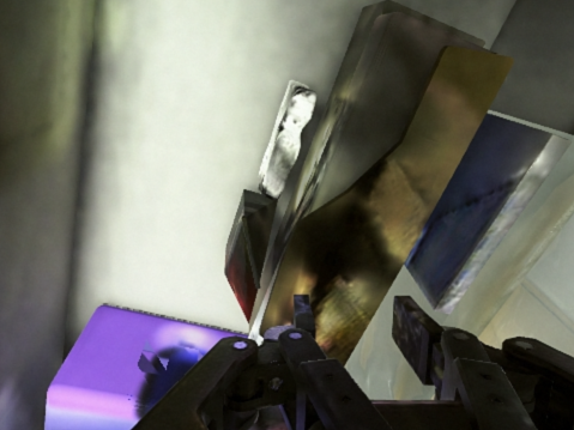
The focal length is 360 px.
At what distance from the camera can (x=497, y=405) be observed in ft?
0.27

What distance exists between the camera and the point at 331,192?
265 mm

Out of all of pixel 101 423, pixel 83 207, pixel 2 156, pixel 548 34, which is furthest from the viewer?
pixel 83 207

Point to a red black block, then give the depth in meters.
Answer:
[258, 225], 0.297 meters

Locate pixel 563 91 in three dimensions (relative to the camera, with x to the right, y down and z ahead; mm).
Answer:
(179, -79, 243)

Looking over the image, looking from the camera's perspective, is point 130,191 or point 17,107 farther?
point 130,191

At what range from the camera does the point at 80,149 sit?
1.108 ft

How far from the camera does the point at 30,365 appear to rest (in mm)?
350

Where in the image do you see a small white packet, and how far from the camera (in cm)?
(302, 103), 28.4 cm

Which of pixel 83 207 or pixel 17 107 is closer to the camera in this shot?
pixel 17 107

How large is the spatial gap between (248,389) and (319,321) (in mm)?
199

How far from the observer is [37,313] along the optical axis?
33.5cm

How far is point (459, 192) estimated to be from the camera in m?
0.26

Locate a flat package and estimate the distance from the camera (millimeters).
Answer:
(403,197), 259 millimeters

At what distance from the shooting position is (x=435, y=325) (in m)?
0.13

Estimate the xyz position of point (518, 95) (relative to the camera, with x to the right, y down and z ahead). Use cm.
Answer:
(17.4, -9.0, 28.1)

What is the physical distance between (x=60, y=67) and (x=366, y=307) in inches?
11.71

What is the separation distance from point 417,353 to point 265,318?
18.2 cm

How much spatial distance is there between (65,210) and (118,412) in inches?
7.67

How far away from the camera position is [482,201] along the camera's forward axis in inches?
9.10
